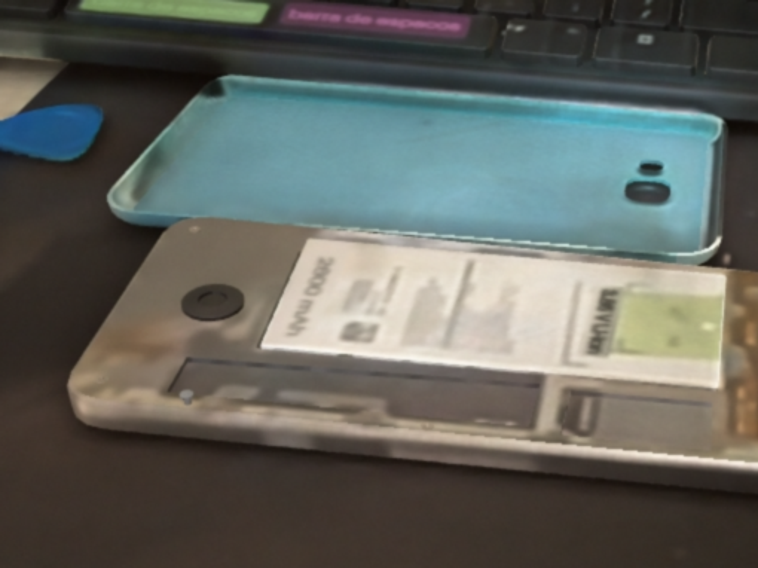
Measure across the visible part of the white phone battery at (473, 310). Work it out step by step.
Actual span ≈ 9.2 cm
Edge pixels: (284, 293), (721, 333)
Apparent span = √((721 − 284)² + (333 − 293)²) = 439 px
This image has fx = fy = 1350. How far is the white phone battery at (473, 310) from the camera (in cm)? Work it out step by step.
Distance = focal length × actual span ÷ apparent span = 1350 × 9.2 ÷ 439 = 28.3 cm
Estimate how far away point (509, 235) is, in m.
0.320
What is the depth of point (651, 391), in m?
0.264
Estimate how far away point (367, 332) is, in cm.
27.6
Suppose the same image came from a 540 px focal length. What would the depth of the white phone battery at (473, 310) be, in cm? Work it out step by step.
Distance = focal length × actual span ÷ apparent span = 540 × 9.2 ÷ 439 = 11.3 cm
